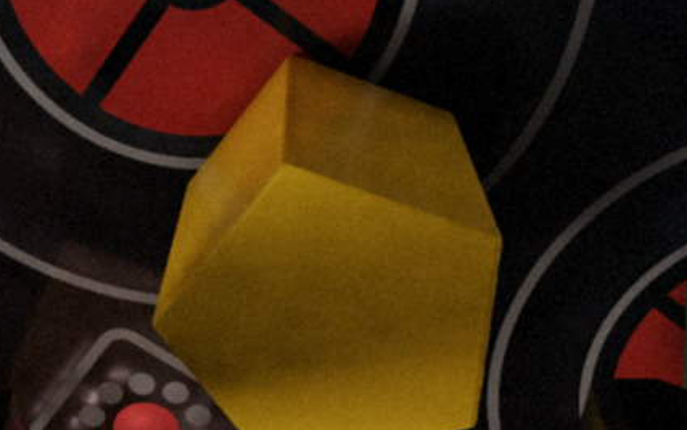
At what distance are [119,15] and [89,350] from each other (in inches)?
2.13

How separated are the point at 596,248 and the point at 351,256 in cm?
5.9

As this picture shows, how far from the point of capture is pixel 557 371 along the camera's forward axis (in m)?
0.161

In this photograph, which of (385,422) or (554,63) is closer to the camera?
(385,422)

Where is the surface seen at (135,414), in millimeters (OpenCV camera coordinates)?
(-34, 33, 162)

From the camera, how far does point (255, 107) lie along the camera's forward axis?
0.135 m

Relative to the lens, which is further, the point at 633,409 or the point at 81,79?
the point at 81,79

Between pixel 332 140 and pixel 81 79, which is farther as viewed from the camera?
pixel 81 79

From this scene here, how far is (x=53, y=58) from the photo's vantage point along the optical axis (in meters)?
0.137

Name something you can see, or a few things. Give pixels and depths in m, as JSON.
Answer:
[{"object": "yellow block", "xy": [343, 298], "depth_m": 0.109}]

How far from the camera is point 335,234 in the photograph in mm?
105

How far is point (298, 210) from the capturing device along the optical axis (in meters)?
0.104

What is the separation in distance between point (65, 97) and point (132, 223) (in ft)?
0.069

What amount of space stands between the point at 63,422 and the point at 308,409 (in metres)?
0.065

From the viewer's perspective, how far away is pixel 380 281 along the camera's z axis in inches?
4.25

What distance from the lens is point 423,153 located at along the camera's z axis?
0.396 ft

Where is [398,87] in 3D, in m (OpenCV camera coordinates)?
(0.008, -0.018, 0.140)

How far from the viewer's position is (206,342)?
4.35 inches
